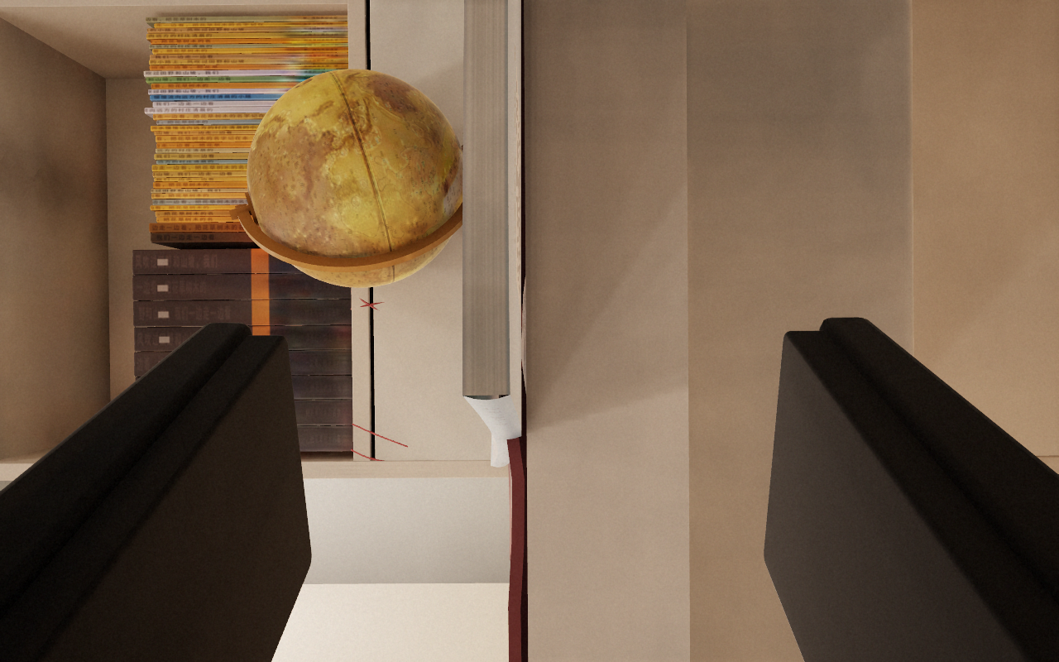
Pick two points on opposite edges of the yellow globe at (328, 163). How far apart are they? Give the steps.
Physical size ≈ 19.9 cm
Edge pixels: (257, 128), (458, 229)
Size in pixels = √((458 - 257)² + (229 - 128)²) = 225 px
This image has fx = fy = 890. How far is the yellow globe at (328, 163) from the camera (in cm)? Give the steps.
Distance from the camera = focal length × physical size / size in pixels = 890 × 19.9 / 225 = 78.7 cm
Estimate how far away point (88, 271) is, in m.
1.202
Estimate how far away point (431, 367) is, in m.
0.972
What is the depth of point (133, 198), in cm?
125.9
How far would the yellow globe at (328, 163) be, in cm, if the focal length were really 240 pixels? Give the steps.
Distance from the camera = focal length × physical size / size in pixels = 240 × 19.9 / 225 = 21.2 cm
